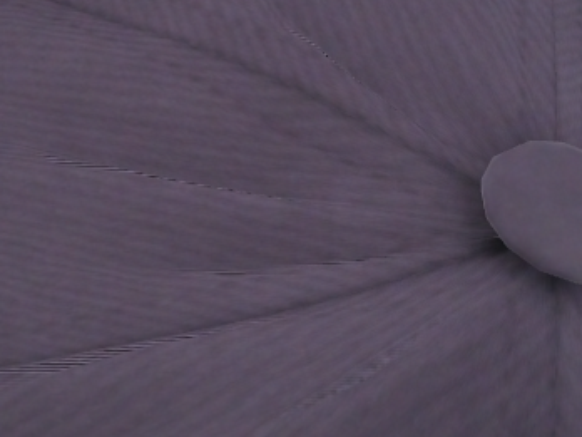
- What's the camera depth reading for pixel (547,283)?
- 99 millimeters
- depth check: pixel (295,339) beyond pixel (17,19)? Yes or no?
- No
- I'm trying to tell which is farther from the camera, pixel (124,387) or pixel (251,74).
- Pixel (251,74)
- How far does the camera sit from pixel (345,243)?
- 103 millimeters
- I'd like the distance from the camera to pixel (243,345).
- 91 millimeters
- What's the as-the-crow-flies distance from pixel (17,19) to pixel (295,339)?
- 53 millimeters
